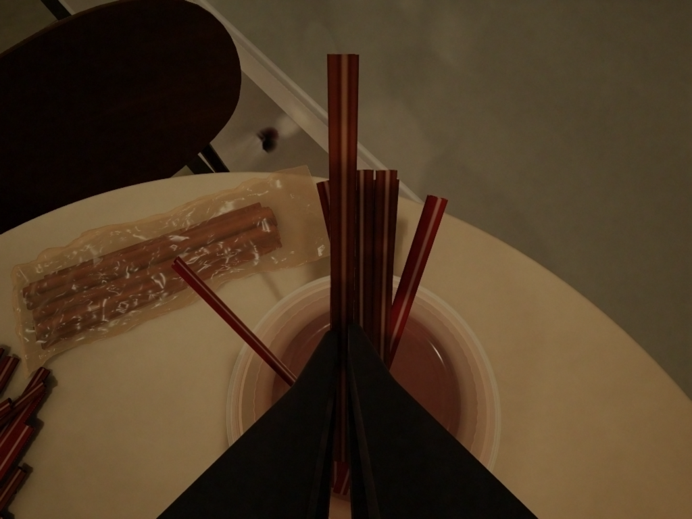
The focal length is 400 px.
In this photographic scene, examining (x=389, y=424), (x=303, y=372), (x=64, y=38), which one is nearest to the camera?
(x=389, y=424)

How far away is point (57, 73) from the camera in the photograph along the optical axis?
38.6cm

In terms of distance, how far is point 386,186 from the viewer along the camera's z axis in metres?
0.11

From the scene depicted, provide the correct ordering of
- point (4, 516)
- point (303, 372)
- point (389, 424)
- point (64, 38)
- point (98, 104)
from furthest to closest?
point (98, 104)
point (64, 38)
point (4, 516)
point (303, 372)
point (389, 424)

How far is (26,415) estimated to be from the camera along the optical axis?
0.18 m

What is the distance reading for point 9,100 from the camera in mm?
383

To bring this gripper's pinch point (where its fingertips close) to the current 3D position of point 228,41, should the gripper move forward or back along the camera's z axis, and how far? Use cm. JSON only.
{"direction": "forward", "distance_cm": 28.3}

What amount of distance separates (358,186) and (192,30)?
0.37 metres

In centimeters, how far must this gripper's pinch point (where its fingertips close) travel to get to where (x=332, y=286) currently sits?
2.1

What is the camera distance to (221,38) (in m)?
0.39

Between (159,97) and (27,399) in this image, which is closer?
(27,399)

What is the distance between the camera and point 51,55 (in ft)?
1.22

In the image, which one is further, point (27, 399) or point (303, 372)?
point (27, 399)

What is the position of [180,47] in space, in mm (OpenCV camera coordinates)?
(-163, -209, 397)

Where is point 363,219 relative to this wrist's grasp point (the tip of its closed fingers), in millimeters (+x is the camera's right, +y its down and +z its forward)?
(6, -36, 2)

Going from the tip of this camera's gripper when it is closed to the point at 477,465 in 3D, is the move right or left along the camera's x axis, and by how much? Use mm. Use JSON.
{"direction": "right", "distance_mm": 18}

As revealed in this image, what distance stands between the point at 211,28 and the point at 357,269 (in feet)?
1.22

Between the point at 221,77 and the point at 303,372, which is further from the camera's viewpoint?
the point at 221,77

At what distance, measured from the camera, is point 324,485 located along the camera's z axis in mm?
91

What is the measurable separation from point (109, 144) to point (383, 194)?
45.9 centimetres

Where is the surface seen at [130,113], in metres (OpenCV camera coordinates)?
(-0.237, -0.160, 0.441)

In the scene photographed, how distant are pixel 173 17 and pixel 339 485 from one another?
1.348 ft

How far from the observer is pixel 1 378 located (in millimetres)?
191

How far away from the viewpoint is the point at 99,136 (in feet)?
1.47

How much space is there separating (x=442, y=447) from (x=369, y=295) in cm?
7.1

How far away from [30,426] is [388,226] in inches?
7.38

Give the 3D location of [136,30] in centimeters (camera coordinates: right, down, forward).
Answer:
(-19.7, -21.4, 37.7)
